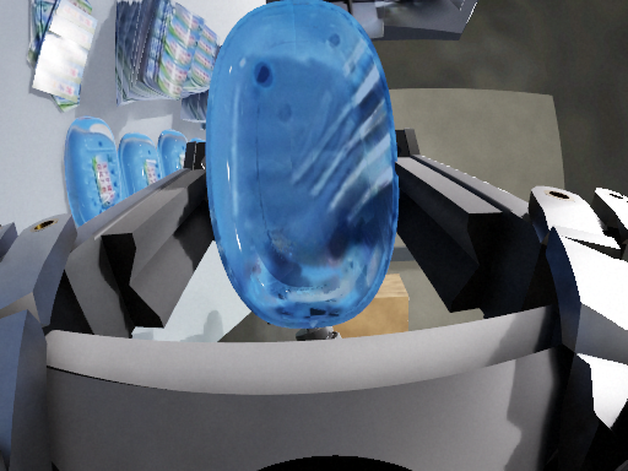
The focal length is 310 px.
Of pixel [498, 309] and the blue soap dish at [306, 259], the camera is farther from the blue soap dish at [306, 259].
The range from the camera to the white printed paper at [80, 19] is 16.5 cm.
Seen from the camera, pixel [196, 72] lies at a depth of 30.5 cm.
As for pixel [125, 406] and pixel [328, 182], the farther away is pixel [328, 182].
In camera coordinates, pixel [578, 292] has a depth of 1.7 cm.
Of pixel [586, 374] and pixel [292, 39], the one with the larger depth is pixel [292, 39].
